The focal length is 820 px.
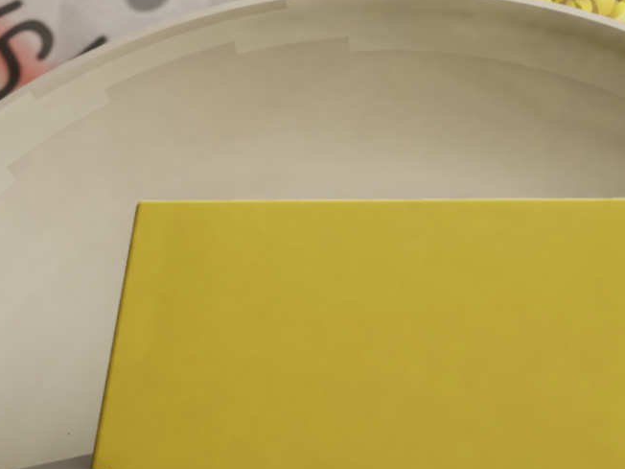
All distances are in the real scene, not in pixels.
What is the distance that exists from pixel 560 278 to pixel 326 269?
2.4 cm

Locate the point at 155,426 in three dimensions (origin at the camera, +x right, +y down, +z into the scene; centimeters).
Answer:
(-1.4, 1.8, 7.8)

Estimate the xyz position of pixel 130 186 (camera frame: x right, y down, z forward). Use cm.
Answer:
(-3.3, -0.9, 15.5)

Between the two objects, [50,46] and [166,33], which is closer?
[166,33]

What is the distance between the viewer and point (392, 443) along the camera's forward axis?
0.075m

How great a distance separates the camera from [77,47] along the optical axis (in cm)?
18.8

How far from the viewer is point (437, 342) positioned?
0.079m

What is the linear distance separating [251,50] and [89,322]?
0.058 m

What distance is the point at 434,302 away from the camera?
81 mm

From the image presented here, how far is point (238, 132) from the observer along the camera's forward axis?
159 mm

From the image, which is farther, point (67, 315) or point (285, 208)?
point (67, 315)

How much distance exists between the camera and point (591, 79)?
151mm

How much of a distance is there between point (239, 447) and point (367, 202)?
2.8cm

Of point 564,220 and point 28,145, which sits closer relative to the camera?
point 564,220

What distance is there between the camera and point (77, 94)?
150 mm

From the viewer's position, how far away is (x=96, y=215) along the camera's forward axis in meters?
0.153

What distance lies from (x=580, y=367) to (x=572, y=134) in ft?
0.286

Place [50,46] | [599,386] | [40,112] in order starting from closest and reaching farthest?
[599,386]
[40,112]
[50,46]

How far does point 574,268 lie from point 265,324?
0.032 m

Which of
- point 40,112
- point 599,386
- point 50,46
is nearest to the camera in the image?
point 599,386

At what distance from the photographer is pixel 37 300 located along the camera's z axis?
0.486 feet

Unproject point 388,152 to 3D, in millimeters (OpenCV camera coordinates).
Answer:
(15, -16, 160)

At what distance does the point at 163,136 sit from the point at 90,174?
1.5 centimetres
